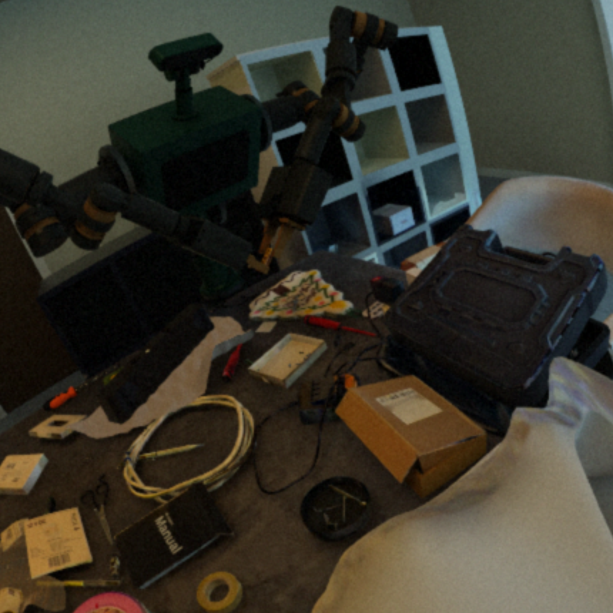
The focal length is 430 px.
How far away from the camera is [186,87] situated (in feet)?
2.724

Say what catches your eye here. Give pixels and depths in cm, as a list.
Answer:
- brown cardboard box (446, 435): 41.9 cm
- black charger (312, 407): 55.1 cm
- black rectangular box (173, 543): 41.3 cm
- black tool case (492, 315): 48.2 cm

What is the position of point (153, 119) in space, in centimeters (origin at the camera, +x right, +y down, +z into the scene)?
(-33.6, -43.7, 87.9)

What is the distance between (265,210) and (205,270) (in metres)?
0.530

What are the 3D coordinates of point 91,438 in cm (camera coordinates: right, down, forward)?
(-37.6, 22.7, 66.3)

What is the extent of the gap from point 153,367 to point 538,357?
0.608m

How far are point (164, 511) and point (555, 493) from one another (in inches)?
16.51

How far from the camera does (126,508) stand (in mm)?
500

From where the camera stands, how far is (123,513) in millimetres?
491

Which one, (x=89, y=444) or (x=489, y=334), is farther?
(x=89, y=444)

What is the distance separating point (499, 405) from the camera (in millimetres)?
438

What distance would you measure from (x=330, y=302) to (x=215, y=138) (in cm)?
45.6

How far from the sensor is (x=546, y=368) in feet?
1.318

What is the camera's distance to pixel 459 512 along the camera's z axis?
0.943ft

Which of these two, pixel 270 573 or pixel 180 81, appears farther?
pixel 180 81

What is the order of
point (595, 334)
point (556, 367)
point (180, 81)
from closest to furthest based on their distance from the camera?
point (556, 367) < point (595, 334) < point (180, 81)

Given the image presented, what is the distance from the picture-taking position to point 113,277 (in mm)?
1641

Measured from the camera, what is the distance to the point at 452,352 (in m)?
0.478
